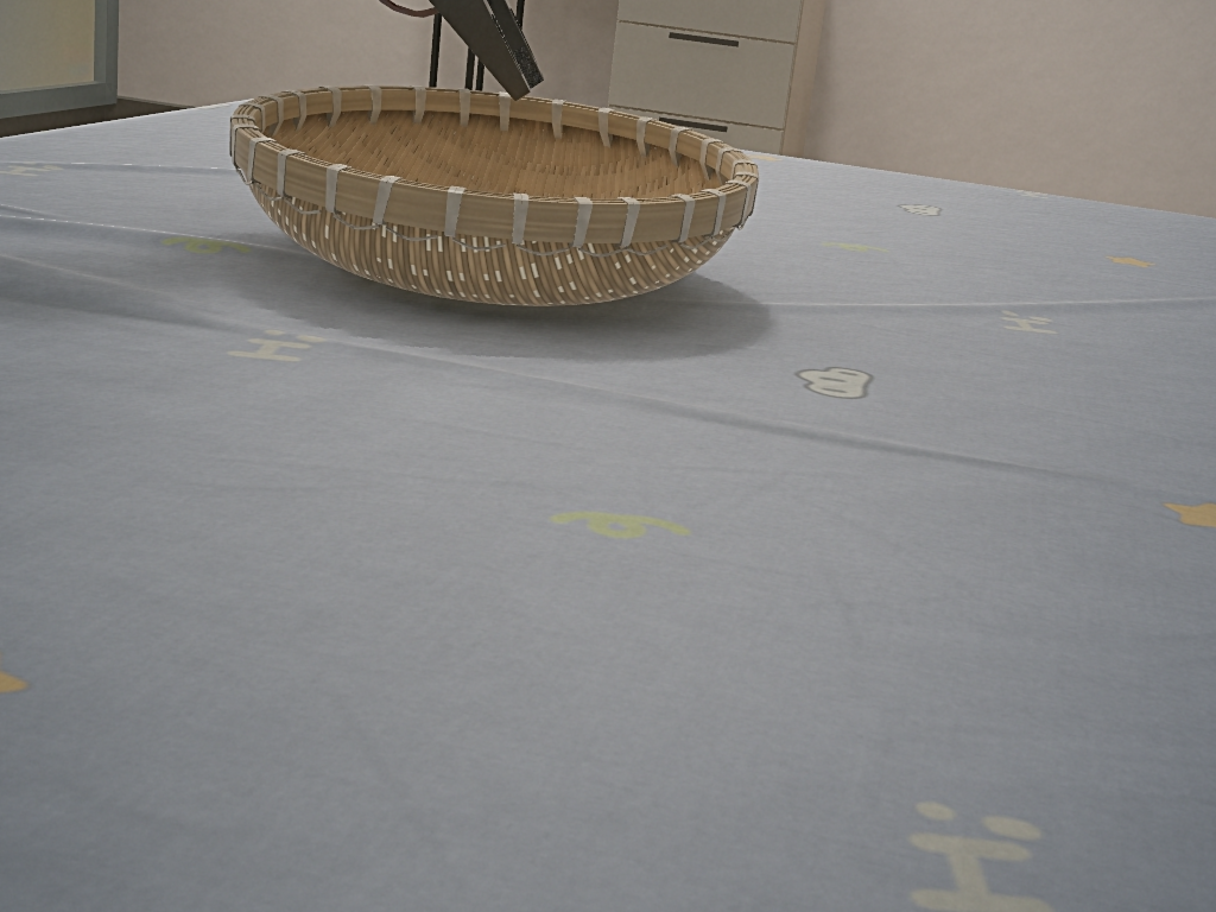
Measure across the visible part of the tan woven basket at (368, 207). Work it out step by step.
Real size: about 25.5 cm
Edge pixels: (236, 171), (744, 223)
Apparent size = sqrt((744 - 236)^2 + (223 - 171)^2) = 511 px
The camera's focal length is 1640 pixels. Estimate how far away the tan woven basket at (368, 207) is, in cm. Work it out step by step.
Distance from the camera = focal length * real size / apparent size = 1640 * 25.5 / 511 = 81.8 cm
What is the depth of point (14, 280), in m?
0.763
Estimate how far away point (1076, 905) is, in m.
0.355
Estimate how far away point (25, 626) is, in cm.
42.7
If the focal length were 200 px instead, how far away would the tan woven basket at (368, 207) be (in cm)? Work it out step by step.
Distance from the camera = focal length * real size / apparent size = 200 * 25.5 / 511 = 10.0 cm
